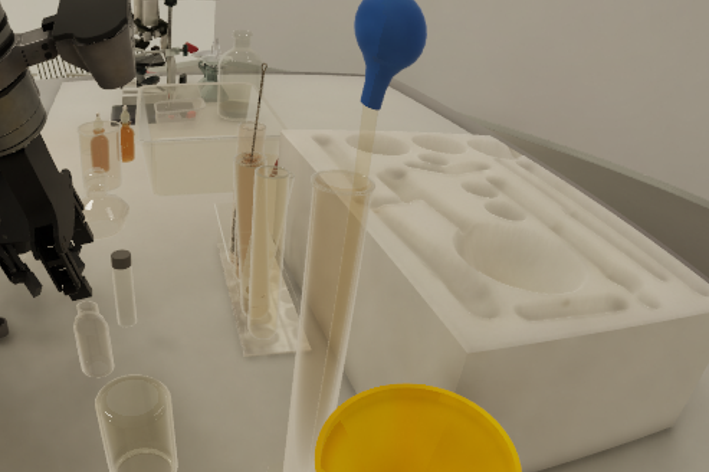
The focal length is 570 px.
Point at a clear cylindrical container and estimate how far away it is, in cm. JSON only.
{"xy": [138, 449], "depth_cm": 37.3}
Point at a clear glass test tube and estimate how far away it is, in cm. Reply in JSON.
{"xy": [271, 266], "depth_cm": 52.3}
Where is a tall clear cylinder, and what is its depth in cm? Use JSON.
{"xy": [338, 292], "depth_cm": 30.8}
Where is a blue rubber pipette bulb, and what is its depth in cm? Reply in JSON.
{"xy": [389, 51], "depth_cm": 23.2}
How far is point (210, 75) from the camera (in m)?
1.43
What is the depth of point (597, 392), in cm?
40.6
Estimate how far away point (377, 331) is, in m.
0.47
